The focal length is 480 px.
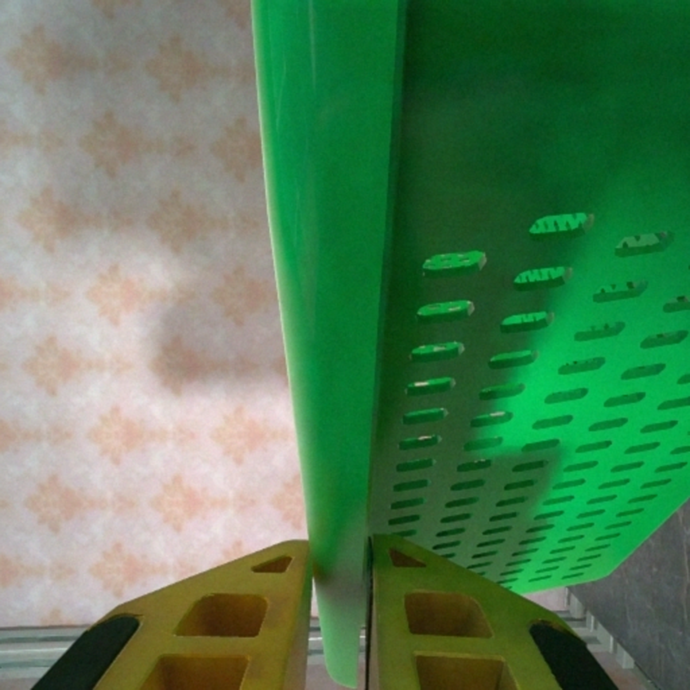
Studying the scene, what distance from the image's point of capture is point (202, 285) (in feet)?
1.582

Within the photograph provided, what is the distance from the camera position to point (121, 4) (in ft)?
1.478

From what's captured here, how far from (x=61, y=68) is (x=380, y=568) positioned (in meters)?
0.548

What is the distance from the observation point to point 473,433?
83 mm

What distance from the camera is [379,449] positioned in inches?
3.21

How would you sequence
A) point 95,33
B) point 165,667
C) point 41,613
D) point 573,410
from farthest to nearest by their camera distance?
1. point 41,613
2. point 95,33
3. point 573,410
4. point 165,667

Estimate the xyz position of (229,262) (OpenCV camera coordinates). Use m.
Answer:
(-0.115, -0.083, 0.482)

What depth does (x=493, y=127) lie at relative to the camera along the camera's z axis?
0.150 feet

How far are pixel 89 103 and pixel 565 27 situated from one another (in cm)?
52.9

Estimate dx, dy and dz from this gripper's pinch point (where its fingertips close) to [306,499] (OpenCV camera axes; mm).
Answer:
(-5, -18, -31)

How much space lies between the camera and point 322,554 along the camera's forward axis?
0.076m

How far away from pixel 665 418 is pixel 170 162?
1.577 feet

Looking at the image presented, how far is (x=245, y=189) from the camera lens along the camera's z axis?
1.564 feet

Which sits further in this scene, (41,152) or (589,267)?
(41,152)

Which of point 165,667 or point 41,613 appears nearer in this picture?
point 165,667

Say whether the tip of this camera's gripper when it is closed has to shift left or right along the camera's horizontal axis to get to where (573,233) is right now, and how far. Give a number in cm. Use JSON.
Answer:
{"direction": "right", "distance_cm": 2.8}

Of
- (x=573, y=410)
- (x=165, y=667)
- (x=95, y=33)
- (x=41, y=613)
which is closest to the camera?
(x=165, y=667)

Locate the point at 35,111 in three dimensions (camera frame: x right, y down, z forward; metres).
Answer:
(-0.289, -0.219, 0.452)

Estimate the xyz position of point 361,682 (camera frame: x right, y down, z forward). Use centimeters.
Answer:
(1.7, 33.4, 47.8)

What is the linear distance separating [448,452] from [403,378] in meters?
0.024

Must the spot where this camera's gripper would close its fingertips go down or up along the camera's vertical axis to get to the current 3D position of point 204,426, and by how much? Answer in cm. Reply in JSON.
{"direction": "down", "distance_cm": 4.5}

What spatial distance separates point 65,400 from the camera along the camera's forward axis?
1.577ft

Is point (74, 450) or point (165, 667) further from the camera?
point (74, 450)

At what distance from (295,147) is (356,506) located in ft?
0.146

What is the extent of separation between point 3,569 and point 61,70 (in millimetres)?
492

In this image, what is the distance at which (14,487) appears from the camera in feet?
1.587

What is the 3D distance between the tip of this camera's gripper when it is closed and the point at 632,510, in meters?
0.080
